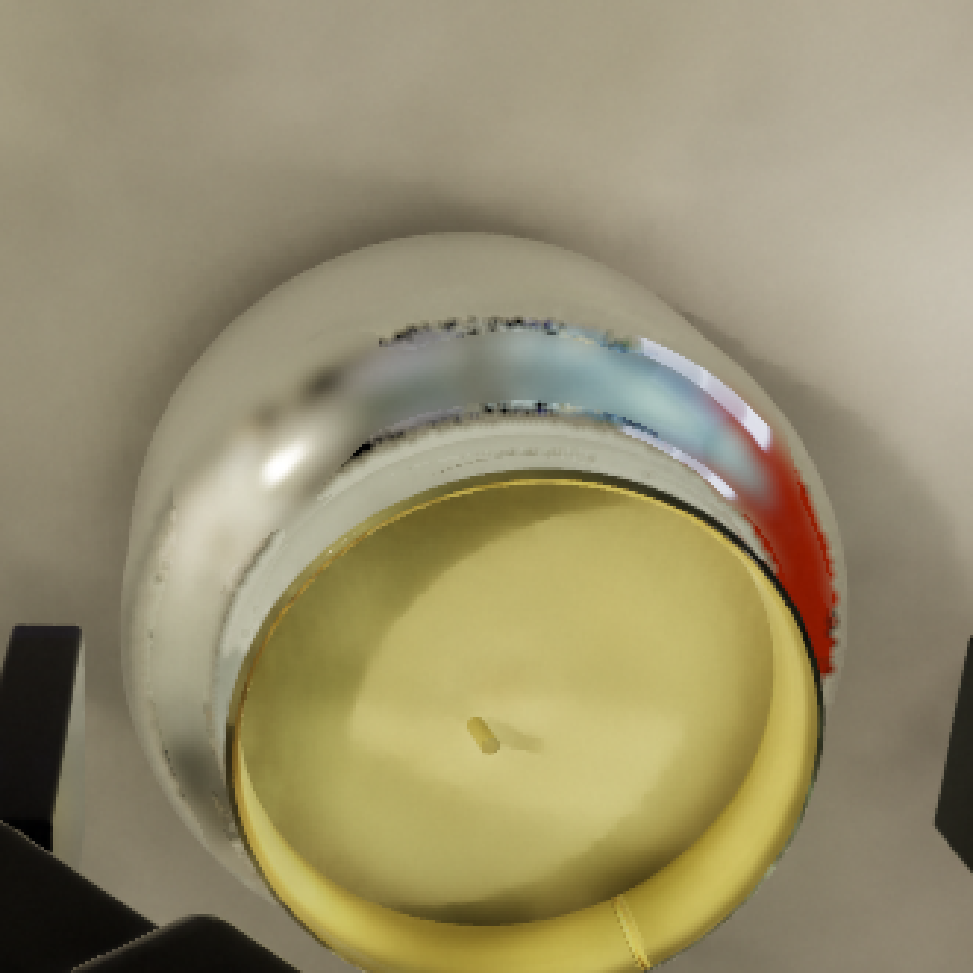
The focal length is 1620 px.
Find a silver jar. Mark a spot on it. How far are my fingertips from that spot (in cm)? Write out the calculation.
Where the fingertips would meet: at (506, 664), depth ≈ 17.2 cm
Silver jar: at (401, 536), depth ≈ 16.4 cm
Forward = object depth - fingertip depth = 16.4 - 17.2 = -0.8 cm
Right of the fingertips ≈ -1.2 cm
Down from the fingertips ≈ -1.4 cm
Distance = sqrt(forward^2 + right^2 + down^2) = sqrt((-0.8)^2 + (-1.2)^2 + (-1.4)^2) = 2.0 cm
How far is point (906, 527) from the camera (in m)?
0.215
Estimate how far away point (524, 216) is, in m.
0.200
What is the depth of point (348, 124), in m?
0.196
